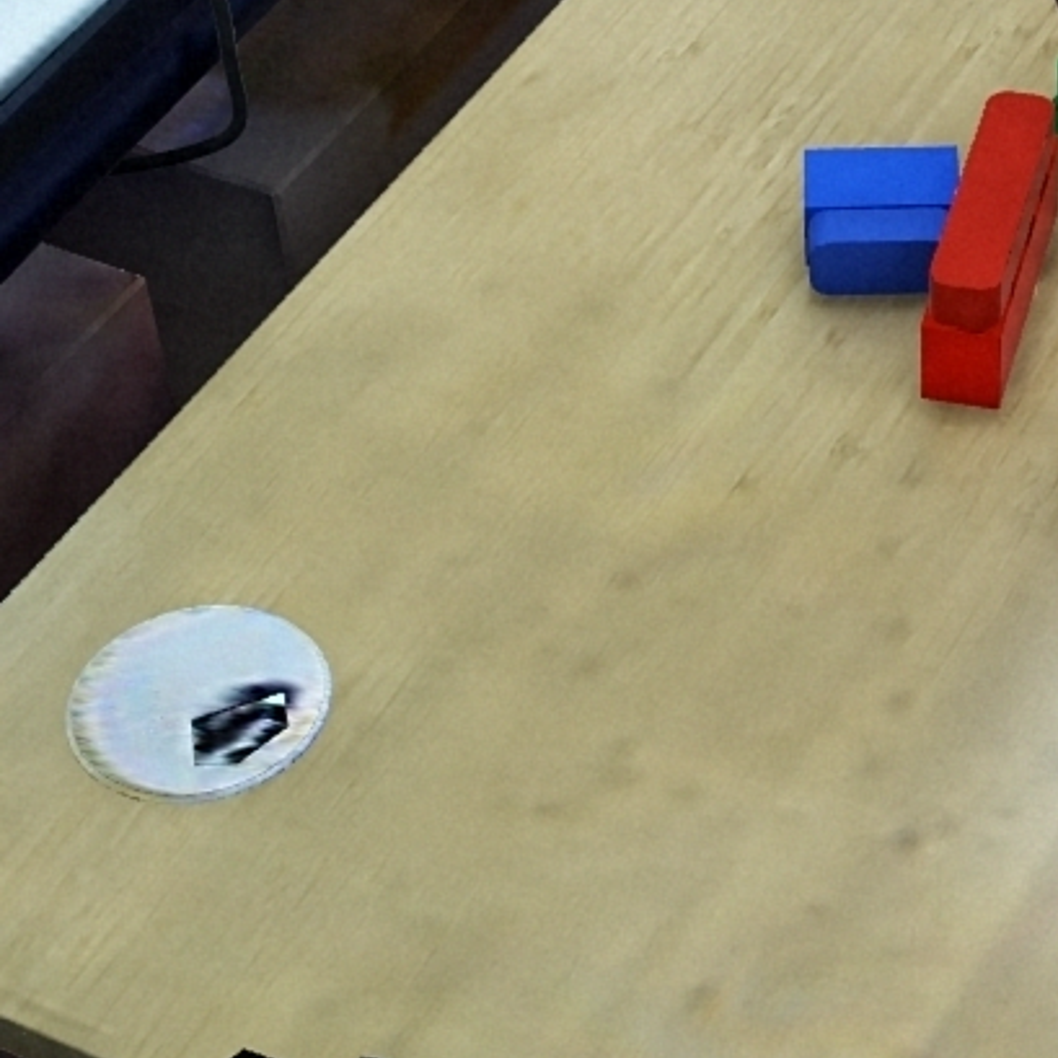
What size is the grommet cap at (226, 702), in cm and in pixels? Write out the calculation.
True span ≈ 9.0 cm
Opposite edges: (72, 702), (323, 702)
Span in the image = 323 − 72 = 251 px
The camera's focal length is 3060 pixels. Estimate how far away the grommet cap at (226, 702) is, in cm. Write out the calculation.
Depth = focal length × true span ÷ span in the image = 3060 × 9.0 ÷ 251 = 109.7 cm
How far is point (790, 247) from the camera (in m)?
1.263
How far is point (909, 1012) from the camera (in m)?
0.987
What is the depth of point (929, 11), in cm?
137.8
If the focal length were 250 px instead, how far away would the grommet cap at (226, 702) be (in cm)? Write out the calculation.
Depth = focal length × true span ÷ span in the image = 250 × 9.0 ÷ 251 = 9.0 cm
